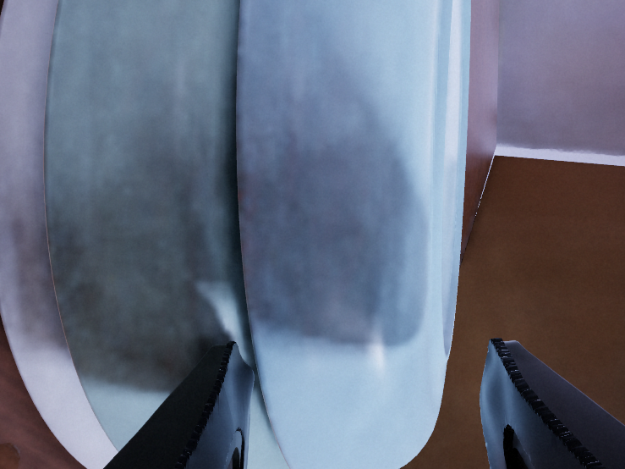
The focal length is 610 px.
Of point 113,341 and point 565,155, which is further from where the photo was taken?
point 565,155

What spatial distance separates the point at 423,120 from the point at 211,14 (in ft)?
0.114

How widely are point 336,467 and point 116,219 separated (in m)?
0.066

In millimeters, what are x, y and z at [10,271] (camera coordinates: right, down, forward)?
(-46, 6, 92)

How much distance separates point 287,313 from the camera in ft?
0.301

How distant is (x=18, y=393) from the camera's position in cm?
10.4

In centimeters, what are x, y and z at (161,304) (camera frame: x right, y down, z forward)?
(-2.2, 1.0, 9.1)

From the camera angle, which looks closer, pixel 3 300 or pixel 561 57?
pixel 3 300

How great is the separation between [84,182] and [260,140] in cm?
2.5

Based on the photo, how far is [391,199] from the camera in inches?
3.56

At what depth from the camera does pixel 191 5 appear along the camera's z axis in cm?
8.4

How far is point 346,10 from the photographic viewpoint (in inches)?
3.35

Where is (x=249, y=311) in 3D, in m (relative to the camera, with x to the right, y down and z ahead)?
(-0.010, 0.012, 0.092)

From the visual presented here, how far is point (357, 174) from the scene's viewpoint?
0.087 metres

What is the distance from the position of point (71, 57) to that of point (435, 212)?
6.6 centimetres

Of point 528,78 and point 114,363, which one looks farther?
point 528,78

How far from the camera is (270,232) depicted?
3.43 inches

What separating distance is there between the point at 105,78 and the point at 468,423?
0.410 meters

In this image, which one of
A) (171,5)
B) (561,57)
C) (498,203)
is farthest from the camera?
(498,203)

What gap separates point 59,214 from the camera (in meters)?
0.086

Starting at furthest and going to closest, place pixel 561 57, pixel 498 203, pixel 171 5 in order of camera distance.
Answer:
pixel 498 203 → pixel 561 57 → pixel 171 5

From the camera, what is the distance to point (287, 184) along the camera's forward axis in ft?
0.281
